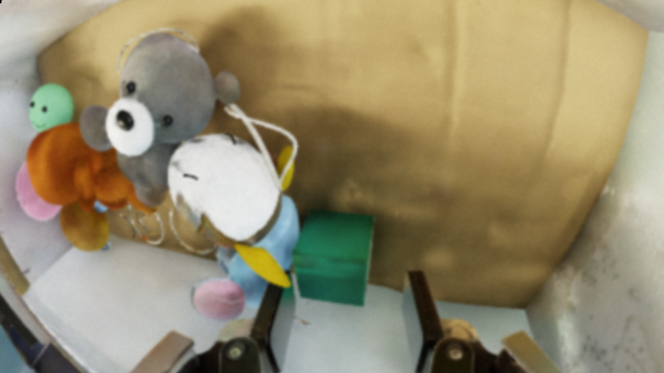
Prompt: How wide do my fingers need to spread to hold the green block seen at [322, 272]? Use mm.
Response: 30

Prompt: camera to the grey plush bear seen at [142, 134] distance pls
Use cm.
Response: 6.7

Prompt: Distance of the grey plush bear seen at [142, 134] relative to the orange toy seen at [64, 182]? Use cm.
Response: 6.1

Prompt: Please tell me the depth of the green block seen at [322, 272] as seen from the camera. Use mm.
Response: 111

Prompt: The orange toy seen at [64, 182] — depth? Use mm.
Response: 76

